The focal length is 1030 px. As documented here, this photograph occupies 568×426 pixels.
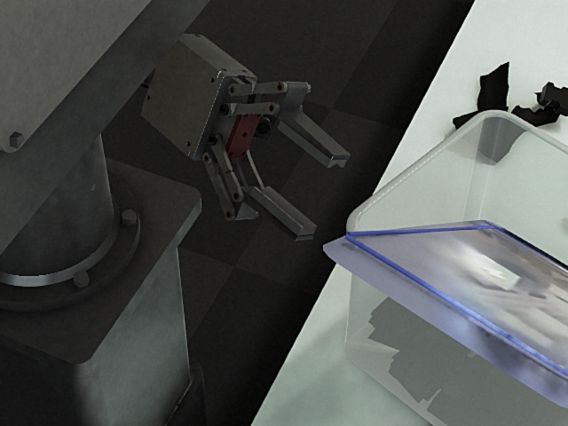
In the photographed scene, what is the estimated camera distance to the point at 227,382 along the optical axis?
5.985 ft

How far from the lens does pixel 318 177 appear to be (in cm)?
216.3

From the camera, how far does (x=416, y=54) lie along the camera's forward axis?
2435mm

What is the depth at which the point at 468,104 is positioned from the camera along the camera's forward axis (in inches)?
47.49

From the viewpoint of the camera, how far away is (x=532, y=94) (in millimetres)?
1219

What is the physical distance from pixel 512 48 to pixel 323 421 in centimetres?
58.3

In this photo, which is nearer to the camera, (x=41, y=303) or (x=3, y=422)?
(x=41, y=303)

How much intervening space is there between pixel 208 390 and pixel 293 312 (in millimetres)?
229

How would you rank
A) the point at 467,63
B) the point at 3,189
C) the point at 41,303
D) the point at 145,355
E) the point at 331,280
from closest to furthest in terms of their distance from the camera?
the point at 3,189 < the point at 41,303 < the point at 145,355 < the point at 331,280 < the point at 467,63

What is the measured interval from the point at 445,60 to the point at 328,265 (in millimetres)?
807

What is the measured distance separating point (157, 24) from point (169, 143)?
163.1 cm

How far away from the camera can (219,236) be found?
6.726 feet

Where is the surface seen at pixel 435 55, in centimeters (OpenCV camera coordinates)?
(35.9, -37.3, 243.4)

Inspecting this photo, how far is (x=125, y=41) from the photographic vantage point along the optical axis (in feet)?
1.879

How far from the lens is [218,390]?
71.33 inches

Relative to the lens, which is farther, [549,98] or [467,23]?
[467,23]

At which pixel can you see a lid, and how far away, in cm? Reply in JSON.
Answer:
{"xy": [503, 290], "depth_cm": 83.3}

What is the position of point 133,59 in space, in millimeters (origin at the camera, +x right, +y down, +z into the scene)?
(-86, -88, 589)
